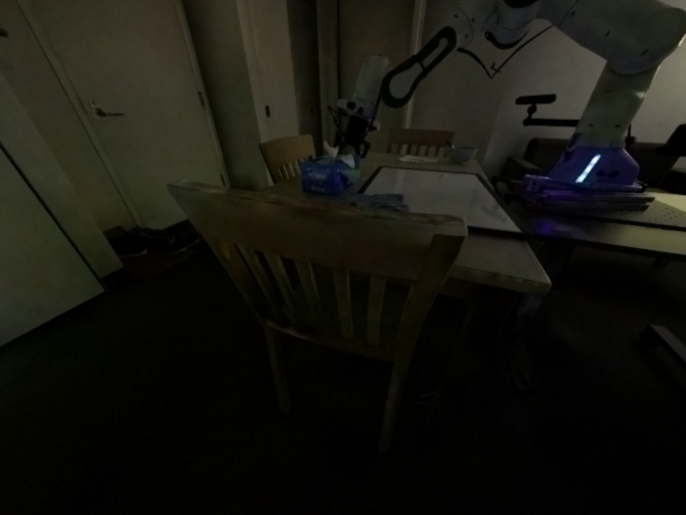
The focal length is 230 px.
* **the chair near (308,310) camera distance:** 72.8 cm.
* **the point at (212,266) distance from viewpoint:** 171.0 cm.
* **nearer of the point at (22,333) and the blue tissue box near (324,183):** The blue tissue box near (324,183).
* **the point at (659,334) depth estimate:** 102.2 cm.
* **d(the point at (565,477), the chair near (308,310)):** 98.3 cm.
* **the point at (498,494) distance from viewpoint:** 70.0 cm.
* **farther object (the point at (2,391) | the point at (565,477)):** The point at (2,391).
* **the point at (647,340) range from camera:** 107.2 cm.
